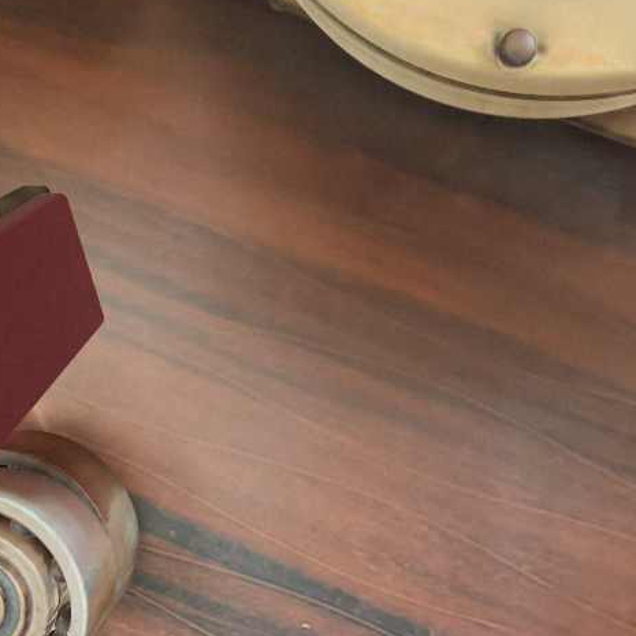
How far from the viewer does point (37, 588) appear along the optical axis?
0.578 feet

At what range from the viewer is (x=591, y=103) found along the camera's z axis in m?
0.127

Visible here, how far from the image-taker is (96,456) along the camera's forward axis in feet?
0.673

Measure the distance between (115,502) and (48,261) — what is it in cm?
15.0

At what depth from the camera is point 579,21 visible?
10.8cm

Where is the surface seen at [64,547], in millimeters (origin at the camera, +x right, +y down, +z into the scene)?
(-76, 70, 173)

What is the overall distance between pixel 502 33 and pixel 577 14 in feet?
0.053

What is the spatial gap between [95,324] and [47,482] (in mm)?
128

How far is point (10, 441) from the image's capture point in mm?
198

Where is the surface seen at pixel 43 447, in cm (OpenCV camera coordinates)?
(-9.5, 4.5, 19.6)

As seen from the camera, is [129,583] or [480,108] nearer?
[480,108]

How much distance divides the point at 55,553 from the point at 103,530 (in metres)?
0.017

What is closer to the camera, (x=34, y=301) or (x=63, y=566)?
(x=34, y=301)

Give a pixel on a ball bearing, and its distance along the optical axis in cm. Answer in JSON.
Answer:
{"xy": [19, 450], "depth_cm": 19.1}

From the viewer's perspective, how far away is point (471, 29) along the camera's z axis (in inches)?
4.48

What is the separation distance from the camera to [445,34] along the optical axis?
11.6 centimetres

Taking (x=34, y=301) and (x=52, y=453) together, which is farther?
(x=52, y=453)

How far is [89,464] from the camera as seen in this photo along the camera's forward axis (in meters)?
0.200
